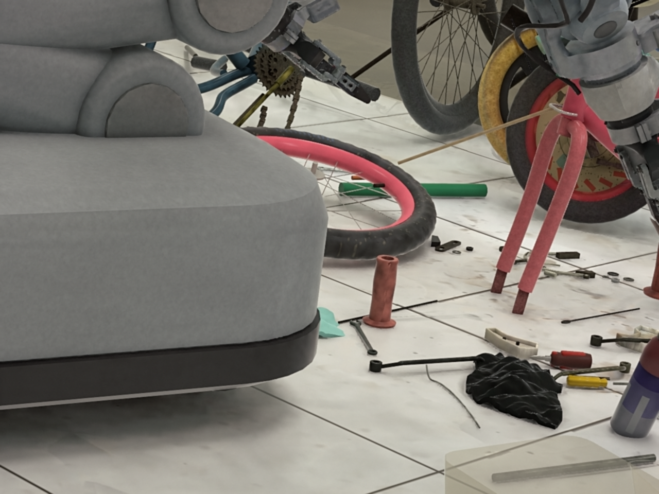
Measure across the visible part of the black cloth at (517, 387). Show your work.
Actual size ≈ 11.5 cm
Edge pixels: (472, 372), (560, 402)
Apparent size = √((560 - 472)² + (402 - 372)²) = 93 px
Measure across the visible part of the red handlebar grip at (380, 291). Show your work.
Actual size ≈ 9.1 cm
Edge pixels: (379, 328), (382, 255)
Apparent size = √((382 - 379)² + (328 - 255)²) = 73 px
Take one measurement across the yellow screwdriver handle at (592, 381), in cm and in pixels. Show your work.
Actual size ≈ 5.0 cm
Edge pixels: (565, 380), (607, 382)
Apparent size = √((607 - 565)² + (382 - 380)²) = 42 px
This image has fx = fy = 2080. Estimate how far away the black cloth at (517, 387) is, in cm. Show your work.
Depth = focal length · actual size / apparent size = 2080 · 11.5 / 93 = 257.2 cm
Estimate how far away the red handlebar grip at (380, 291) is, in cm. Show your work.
Depth = focal length · actual size / apparent size = 2080 · 9.1 / 73 = 259.3 cm
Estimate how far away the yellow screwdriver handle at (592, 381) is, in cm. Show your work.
Depth = focal length · actual size / apparent size = 2080 · 5.0 / 42 = 247.6 cm
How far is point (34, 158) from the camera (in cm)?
209.6
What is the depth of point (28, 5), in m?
2.139
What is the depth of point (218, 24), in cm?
224.4
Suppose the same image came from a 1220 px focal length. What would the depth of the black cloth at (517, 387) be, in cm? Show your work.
Depth = focal length · actual size / apparent size = 1220 · 11.5 / 93 = 150.9 cm
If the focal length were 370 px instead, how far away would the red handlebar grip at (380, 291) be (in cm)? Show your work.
Depth = focal length · actual size / apparent size = 370 · 9.1 / 73 = 46.1 cm
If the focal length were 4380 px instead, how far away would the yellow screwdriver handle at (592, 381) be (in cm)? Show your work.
Depth = focal length · actual size / apparent size = 4380 · 5.0 / 42 = 521.4 cm
